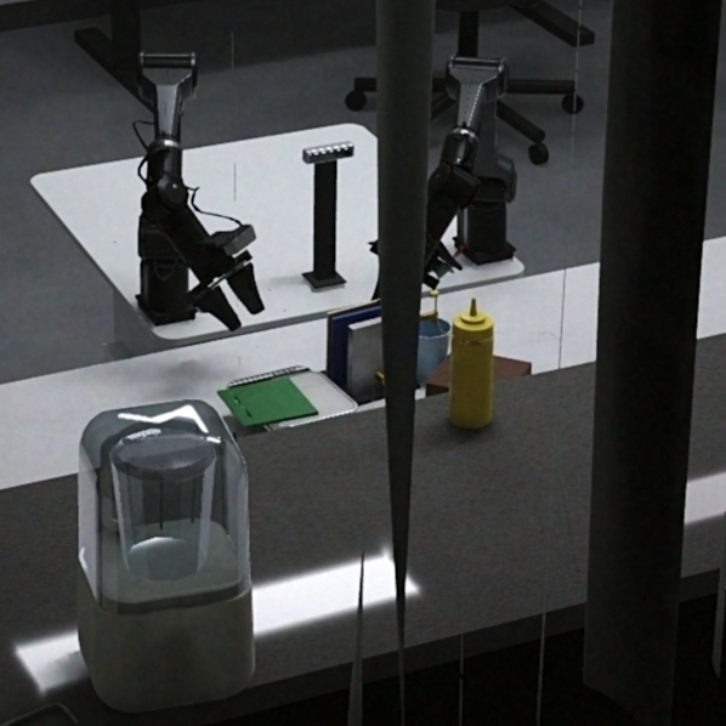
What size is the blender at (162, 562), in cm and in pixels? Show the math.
Physical size ≈ 36.9 cm
Edges: (155, 403), (169, 707)
Size in pixels = √((169 - 155)² + (707 - 403)²) = 304 px
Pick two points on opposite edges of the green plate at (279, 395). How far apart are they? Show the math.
Physical size ≈ 12.4 cm
Edges: (229, 410), (305, 396)
Size in pixels = √((305 - 229)² + (410 - 396)²) = 77 px
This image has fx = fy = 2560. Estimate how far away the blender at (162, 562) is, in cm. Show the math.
Distance from the camera = focal length · physical size / size in pixels = 2560 · 36.9 / 304 = 310.7 cm
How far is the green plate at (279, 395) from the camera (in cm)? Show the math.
Distance from the camera = focal length · physical size / size in pixels = 2560 · 12.4 / 77 = 412.3 cm
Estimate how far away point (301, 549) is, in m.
3.444
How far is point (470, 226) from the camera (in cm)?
444.6
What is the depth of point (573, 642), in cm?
337.6
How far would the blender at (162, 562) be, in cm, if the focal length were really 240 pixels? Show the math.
Distance from the camera = focal length · physical size / size in pixels = 240 · 36.9 / 304 = 29.1 cm
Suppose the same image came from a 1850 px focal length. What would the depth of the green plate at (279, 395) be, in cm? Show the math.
Distance from the camera = focal length · physical size / size in pixels = 1850 · 12.4 / 77 = 297.9 cm
